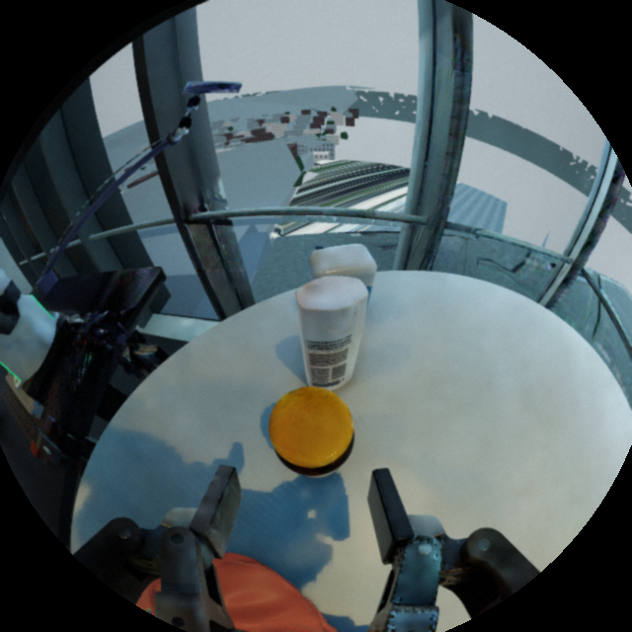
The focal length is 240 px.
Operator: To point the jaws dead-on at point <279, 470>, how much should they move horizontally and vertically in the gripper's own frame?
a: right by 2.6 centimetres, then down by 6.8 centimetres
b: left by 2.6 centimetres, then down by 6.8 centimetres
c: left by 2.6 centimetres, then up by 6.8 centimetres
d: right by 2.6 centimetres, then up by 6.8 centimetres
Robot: b
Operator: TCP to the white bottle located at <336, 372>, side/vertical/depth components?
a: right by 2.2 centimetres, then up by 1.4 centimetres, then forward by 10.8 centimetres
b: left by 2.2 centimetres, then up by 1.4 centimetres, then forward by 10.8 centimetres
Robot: a
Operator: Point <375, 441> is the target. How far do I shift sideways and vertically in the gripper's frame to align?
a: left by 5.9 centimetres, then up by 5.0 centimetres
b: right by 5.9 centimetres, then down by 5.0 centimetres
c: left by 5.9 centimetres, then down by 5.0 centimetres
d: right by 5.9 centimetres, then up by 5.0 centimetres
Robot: b
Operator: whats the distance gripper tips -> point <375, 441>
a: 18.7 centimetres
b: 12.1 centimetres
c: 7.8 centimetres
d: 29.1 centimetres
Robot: b
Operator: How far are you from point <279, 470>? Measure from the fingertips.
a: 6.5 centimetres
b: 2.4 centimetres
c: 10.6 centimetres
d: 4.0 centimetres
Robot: c
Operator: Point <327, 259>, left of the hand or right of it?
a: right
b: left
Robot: a
